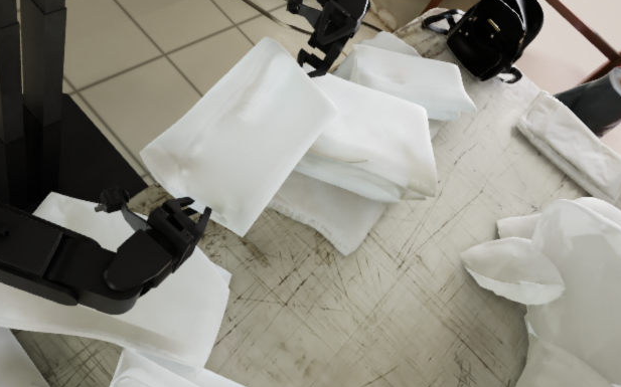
1. Depth estimate for the black leather backpack located at (x=496, y=19), please.
[A] 37 cm
[B] 162 cm
[C] 78 cm
[D] 18 cm
[B]
2. Depth estimate for the point at (x=521, y=333), please.
[A] 280 cm
[B] 29 cm
[C] 61 cm
[D] 131 cm
[D]
3. Depth estimate for the point at (x=539, y=119), please.
[A] 66 cm
[B] 282 cm
[C] 174 cm
[D] 107 cm
[C]
4. Depth estimate for the point at (x=41, y=378), please.
[A] 81 cm
[B] 52 cm
[A]
5. Depth estimate for the point at (x=561, y=123), please.
[A] 176 cm
[B] 121 cm
[C] 57 cm
[D] 83 cm
[A]
